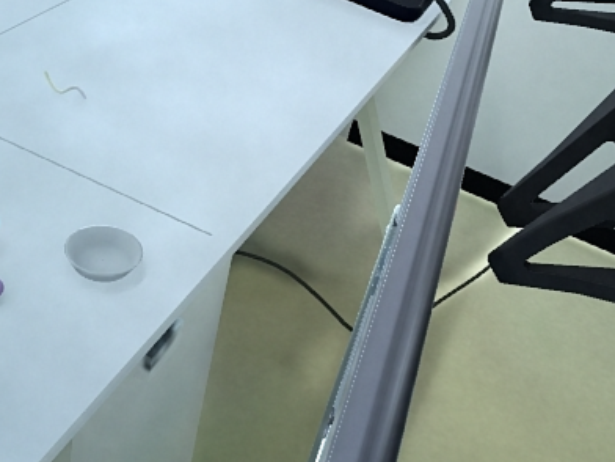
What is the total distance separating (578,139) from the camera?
0.39 metres

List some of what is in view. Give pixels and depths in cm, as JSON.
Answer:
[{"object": "whiteboard", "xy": [372, 388], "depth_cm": 26.7}, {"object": "bowl", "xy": [91, 260], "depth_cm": 116.9}]

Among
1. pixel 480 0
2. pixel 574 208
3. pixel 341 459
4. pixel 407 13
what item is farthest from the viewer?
pixel 407 13

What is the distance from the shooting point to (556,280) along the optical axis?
1.218ft

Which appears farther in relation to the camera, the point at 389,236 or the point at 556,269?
the point at 389,236

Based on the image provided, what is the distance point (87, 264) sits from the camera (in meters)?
1.16

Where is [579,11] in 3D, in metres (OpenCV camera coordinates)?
(0.191, -0.153, 0.622)

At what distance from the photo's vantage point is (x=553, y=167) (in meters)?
0.40

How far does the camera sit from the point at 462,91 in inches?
16.85

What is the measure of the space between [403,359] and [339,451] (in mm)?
44

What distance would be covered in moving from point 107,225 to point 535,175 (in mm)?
881

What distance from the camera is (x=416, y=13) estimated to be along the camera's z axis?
1978 mm

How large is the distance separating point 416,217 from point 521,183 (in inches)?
3.46

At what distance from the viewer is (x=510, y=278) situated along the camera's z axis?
38.1 cm

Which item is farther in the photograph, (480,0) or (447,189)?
(480,0)

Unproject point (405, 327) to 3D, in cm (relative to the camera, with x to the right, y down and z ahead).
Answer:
(3.2, 3.1, 29.1)

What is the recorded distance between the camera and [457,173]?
369mm

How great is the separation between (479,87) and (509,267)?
0.336 feet
